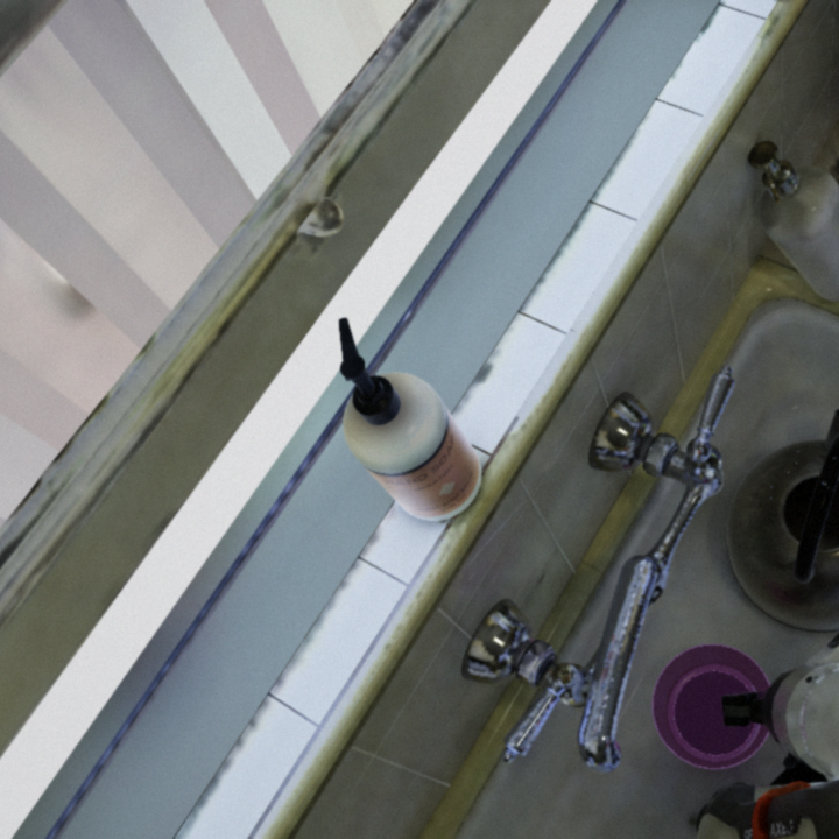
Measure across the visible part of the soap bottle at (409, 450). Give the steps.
True size ≈ 6.4 cm
Edge pixels: (374, 477), (453, 418)
Size in the image = √((453 − 374)² + (477 − 418)²) = 99 px
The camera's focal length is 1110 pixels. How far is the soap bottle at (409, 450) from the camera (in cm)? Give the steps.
Depth = focal length × true size ÷ size in the image = 1110 × 6.4 ÷ 99 = 71.8 cm
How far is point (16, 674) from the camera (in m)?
0.529
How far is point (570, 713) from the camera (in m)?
1.081
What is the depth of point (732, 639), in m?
1.166
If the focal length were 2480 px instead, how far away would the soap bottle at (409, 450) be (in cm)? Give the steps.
Depth = focal length × true size ÷ size in the image = 2480 × 6.4 ÷ 99 = 160.3 cm
